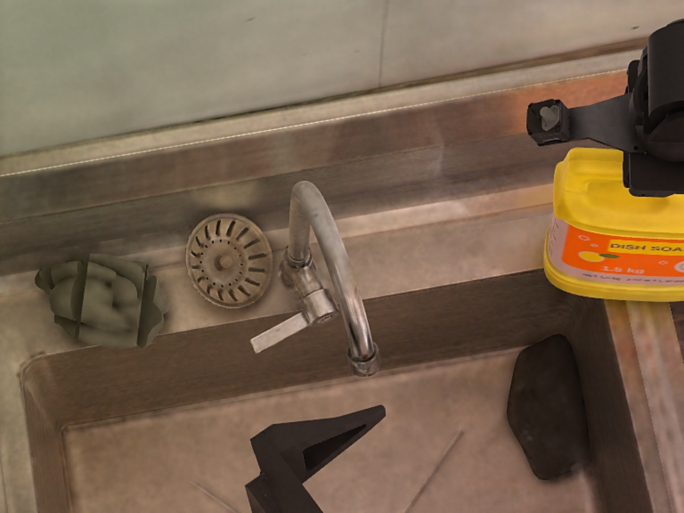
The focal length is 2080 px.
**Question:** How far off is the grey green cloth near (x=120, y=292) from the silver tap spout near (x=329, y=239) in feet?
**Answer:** 1.0ft

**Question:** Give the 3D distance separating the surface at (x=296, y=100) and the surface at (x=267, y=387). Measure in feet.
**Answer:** 1.2ft

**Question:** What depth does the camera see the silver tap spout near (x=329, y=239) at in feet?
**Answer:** 4.9ft

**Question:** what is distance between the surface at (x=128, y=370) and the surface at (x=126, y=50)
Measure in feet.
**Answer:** 1.3ft

